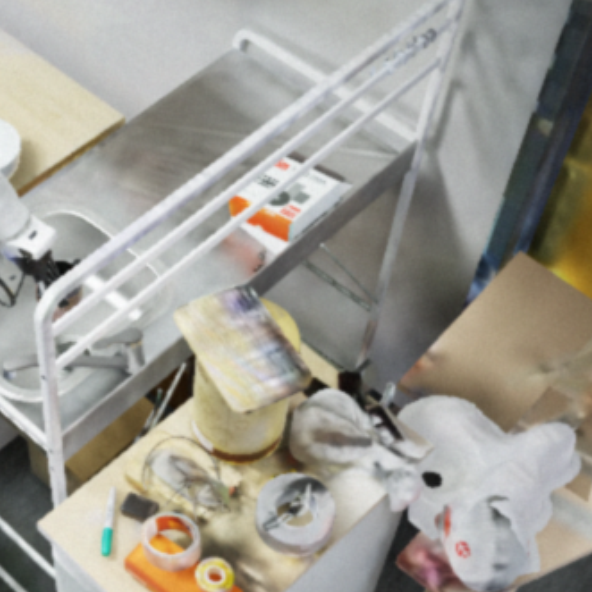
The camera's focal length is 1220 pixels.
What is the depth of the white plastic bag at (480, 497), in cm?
238.3
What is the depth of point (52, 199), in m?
2.656
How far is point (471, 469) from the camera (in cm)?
228.8
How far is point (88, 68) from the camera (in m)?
3.485
